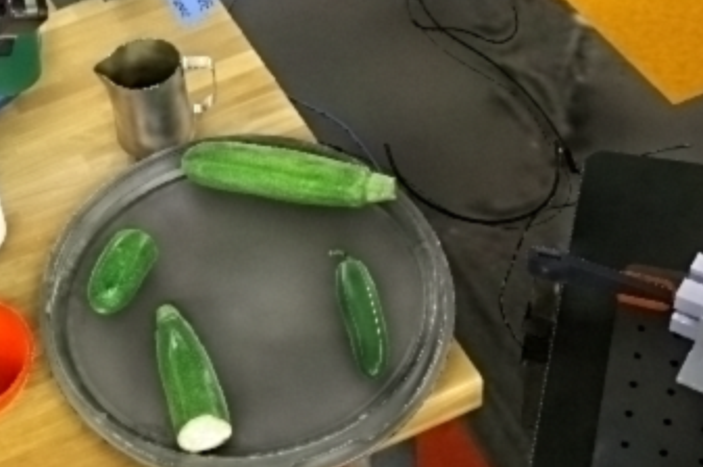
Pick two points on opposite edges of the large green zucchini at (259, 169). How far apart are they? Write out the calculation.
Actual size ≈ 18.6 cm
Opposite edges: (184, 156), (396, 194)
Size in pixels = √((396 - 184)² + (194 - 156)²) = 215 px
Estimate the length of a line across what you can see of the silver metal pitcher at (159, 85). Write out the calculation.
Actual size ≈ 10.0 cm
Opposite edges: (143, 40), (180, 143)
Size in pixels = √((180 - 143)² + (143 - 40)²) = 109 px
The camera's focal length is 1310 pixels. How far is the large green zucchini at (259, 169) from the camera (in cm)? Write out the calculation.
Distance from the camera = focal length · actual size / size in pixels = 1310 · 18.6 / 215 = 113.3 cm
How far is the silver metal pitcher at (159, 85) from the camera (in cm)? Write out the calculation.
Distance from the camera = focal length · actual size / size in pixels = 1310 · 10.0 / 109 = 120.2 cm
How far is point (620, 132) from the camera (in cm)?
216.5
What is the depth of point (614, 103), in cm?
221.6
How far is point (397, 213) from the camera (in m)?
1.093
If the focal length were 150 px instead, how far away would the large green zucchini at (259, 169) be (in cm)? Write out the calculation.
Distance from the camera = focal length · actual size / size in pixels = 150 · 18.6 / 215 = 13.0 cm
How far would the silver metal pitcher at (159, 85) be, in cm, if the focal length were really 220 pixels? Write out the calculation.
Distance from the camera = focal length · actual size / size in pixels = 220 · 10.0 / 109 = 20.2 cm
